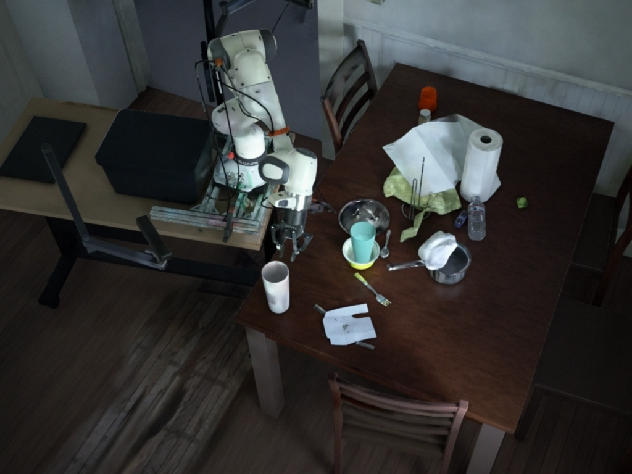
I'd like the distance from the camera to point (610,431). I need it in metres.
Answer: 3.13 m
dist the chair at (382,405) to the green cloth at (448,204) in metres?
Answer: 0.89 m
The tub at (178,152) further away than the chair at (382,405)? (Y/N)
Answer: Y
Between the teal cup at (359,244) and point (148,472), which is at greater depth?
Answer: point (148,472)
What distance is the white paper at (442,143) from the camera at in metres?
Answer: 2.99 m
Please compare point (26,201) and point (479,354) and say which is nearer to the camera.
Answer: point (479,354)
